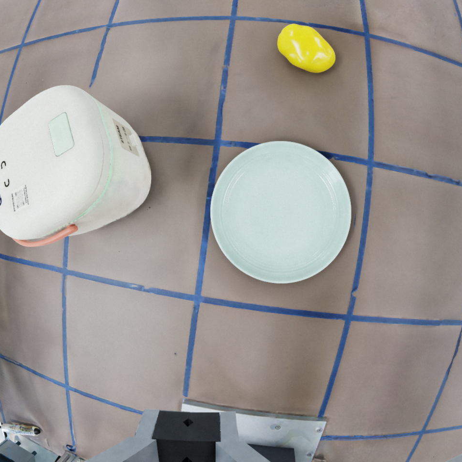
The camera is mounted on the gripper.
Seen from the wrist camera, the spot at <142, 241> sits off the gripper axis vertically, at 3.8cm up.
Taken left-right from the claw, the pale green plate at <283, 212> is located 10.8cm to the right.
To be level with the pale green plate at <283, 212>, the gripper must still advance 33.5cm.
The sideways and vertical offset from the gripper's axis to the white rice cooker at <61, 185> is 14.7cm to the left and 10.6cm up.
